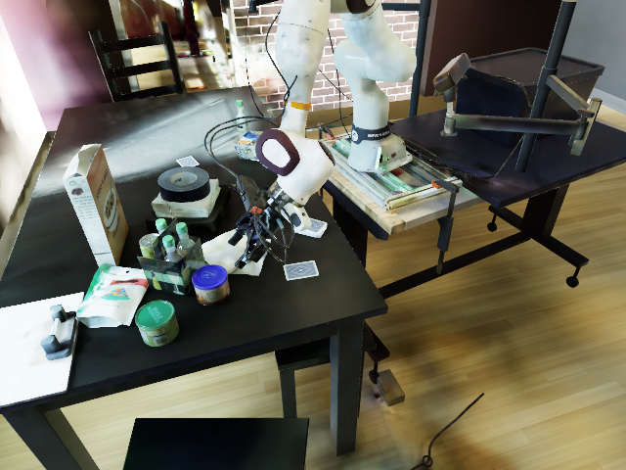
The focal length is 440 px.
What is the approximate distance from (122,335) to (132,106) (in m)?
1.561

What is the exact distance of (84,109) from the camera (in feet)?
7.277

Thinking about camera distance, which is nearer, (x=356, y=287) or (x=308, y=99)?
(x=308, y=99)

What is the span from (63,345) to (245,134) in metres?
1.020

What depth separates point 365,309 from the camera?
42.57 inches

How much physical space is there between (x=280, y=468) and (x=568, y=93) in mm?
1189

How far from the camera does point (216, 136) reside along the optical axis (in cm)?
191.5

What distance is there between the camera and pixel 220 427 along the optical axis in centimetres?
114.9

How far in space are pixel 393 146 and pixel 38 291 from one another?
3.653 feet

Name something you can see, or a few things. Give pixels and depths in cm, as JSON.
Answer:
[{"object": "blue lid", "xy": [204, 275], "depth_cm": 110.2}, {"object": "chair", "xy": [146, 41], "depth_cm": 238.2}, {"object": "cereal box", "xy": [80, 177], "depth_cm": 105.9}, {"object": "blue lidded tub", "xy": [217, 294], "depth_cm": 108.7}, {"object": "green lid", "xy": [155, 309], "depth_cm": 101.2}, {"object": "white package", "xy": [111, 283], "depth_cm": 115.6}]

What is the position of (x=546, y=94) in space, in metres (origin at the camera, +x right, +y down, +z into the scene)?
(0.684, -0.411, 1.296)

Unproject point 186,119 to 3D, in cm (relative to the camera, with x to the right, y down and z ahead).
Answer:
(-59.4, -53.9, 207.3)

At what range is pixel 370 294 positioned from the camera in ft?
3.687

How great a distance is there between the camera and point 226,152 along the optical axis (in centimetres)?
179.1

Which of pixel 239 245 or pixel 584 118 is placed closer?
pixel 584 118

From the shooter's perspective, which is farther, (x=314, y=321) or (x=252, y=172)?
(x=252, y=172)

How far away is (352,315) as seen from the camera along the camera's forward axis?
1.067m

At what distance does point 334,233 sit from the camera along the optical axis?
1.334 meters
